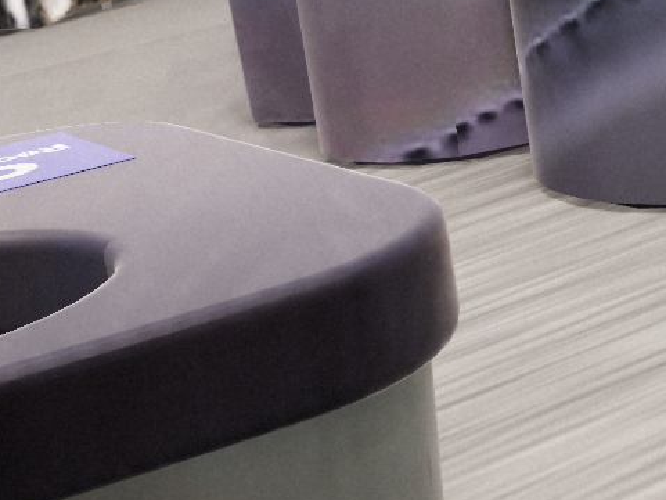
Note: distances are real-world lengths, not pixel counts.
<question>I want to know how far the point at <10, 463> is from the point at <117, 243>.</question>
<answer>98 millimeters</answer>
<question>The point at <33, 463> is how far from the camera?</question>
<answer>Estimated at 331 millimeters.</answer>
<question>How far back from the lens is the point at <506, 495>?</question>
<answer>Approximately 1540 millimeters.</answer>
<question>Let me know the depth of the point at <173, 213>.</question>
<answer>The depth is 437 millimeters.</answer>
<question>Hey, which is nearer the camera, the point at <10, 463> or the point at <117, 243>?</question>
<answer>The point at <10, 463> is the nearer one.</answer>
<question>Give the 3D distance separating the point at <173, 213> and the point at <506, 495>.</question>
<answer>Approximately 1145 millimeters.</answer>
<question>what is the distance from camera to the point at <315, 205> minus the distance to the point at <208, 319></question>
<answer>Something like 75 millimeters.</answer>
